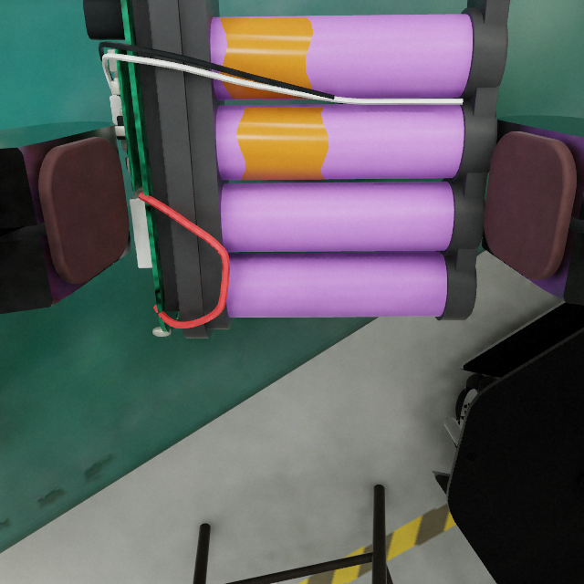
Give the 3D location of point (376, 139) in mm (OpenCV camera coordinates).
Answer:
(21, -38, 135)

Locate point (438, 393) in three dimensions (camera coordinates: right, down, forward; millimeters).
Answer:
(269, 187, 1004)

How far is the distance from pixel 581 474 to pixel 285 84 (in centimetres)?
79.7

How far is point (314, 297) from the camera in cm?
15.2

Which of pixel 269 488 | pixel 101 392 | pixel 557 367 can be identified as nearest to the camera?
pixel 101 392

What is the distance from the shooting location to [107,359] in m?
0.228

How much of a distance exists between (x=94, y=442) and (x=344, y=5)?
0.665 feet

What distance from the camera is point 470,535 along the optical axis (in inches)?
30.54

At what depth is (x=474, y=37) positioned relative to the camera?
0.410 feet

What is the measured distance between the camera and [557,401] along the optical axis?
0.741 m

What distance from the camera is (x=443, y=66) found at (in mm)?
128

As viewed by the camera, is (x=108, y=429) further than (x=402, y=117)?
Yes

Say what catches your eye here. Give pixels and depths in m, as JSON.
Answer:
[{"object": "purple battery pack", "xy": [182, 248], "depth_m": 0.143}]

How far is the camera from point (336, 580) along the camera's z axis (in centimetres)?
106.9

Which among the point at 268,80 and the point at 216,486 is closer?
the point at 268,80

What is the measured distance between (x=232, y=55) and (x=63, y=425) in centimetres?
17.6

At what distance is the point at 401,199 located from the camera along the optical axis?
0.143 m

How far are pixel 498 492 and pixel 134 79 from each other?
2.583ft
